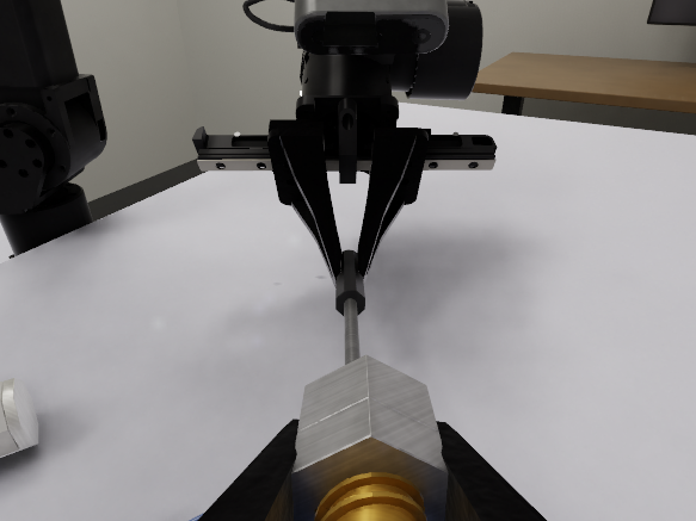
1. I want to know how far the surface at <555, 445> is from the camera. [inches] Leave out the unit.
7.7
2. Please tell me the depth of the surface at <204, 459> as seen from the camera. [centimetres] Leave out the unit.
19.1
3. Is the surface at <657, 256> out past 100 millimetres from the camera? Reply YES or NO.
YES
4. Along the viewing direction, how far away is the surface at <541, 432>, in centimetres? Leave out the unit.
20.1
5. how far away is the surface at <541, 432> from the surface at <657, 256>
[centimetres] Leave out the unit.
20.1
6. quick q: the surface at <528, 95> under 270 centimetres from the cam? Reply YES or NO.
YES
